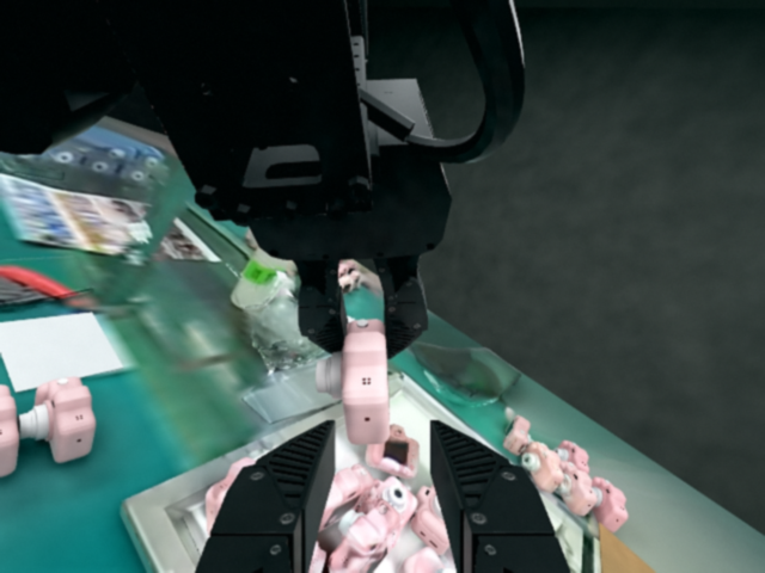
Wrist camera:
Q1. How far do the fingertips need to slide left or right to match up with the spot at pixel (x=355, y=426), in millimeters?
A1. My estimate is 17 mm left.

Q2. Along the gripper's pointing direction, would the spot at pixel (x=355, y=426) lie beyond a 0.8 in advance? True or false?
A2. True.

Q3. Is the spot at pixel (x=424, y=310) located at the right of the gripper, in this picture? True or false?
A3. True.

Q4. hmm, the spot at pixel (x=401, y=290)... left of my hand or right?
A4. right

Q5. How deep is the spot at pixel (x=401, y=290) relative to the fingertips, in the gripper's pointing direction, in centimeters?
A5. Around 2.4 cm to go.

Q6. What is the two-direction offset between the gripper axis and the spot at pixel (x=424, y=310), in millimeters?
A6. The gripper should go 27 mm right and 65 mm up.

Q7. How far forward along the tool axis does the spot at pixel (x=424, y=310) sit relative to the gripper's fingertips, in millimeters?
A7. Approximately 42 mm.

